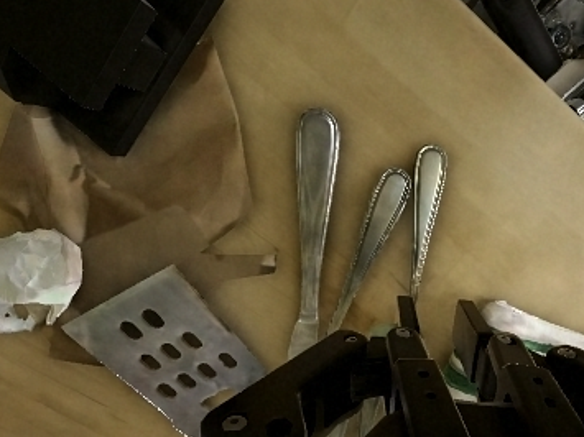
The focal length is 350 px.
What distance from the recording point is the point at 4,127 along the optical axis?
25.1 centimetres

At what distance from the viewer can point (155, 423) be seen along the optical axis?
0.269 m

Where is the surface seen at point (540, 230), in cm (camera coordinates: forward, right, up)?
(18.4, 14.9, -0.8)

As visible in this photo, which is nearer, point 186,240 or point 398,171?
point 398,171

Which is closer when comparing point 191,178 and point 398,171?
point 398,171

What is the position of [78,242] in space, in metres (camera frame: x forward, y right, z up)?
(0.245, -0.121, -0.021)

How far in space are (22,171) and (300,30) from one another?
17.7 centimetres

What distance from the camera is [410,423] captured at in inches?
2.60

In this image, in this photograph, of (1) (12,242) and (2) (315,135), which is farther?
(1) (12,242)

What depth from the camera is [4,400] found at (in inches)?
11.55

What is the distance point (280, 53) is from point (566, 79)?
0.822ft

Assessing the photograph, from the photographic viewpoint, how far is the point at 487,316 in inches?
7.30

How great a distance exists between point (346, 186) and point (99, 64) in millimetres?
119

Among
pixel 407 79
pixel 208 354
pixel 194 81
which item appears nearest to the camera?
pixel 407 79

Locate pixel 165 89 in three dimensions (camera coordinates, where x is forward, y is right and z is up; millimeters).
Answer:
(217, -58, 61)

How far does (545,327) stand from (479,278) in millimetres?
54

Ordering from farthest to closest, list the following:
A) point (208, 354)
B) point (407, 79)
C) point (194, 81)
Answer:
point (208, 354) → point (194, 81) → point (407, 79)

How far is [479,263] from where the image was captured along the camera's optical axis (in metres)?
0.195

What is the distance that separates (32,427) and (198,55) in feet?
0.982

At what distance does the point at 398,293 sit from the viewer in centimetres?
21.0

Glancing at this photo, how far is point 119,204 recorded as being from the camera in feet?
0.774

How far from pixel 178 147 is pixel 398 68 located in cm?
12.7

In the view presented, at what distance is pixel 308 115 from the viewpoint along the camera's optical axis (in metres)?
0.199
